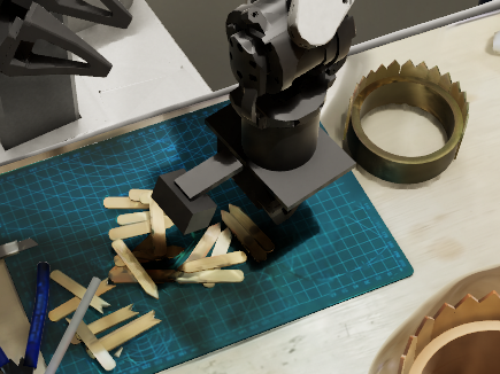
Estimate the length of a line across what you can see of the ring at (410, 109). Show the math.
Actual size ≈ 10.7 cm
Edges: (397, 183), (418, 64)
Size in the image = √((418 - 397)² + (183 - 64)²) = 121 px
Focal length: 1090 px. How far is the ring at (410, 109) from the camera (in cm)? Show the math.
Distance from the camera = focal length × actual size / size in the image = 1090 × 10.7 / 121 = 96.4 cm
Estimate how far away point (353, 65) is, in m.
1.016
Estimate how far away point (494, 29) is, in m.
1.039
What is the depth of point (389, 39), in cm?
105.8
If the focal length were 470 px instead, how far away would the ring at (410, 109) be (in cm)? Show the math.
Distance from the camera = focal length × actual size / size in the image = 470 × 10.7 / 121 = 41.6 cm
